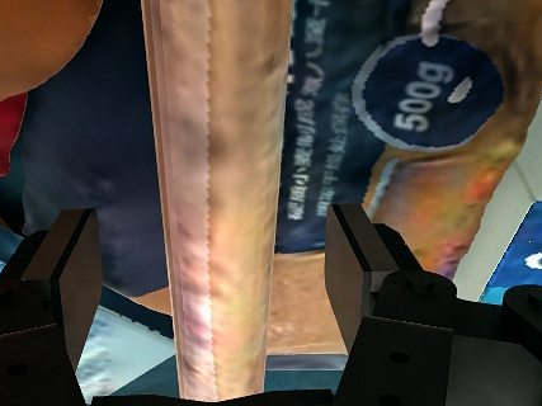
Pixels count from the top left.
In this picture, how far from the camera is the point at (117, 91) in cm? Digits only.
14.3
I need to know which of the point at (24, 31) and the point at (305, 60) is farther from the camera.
point at (305, 60)
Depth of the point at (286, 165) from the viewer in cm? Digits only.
16.2
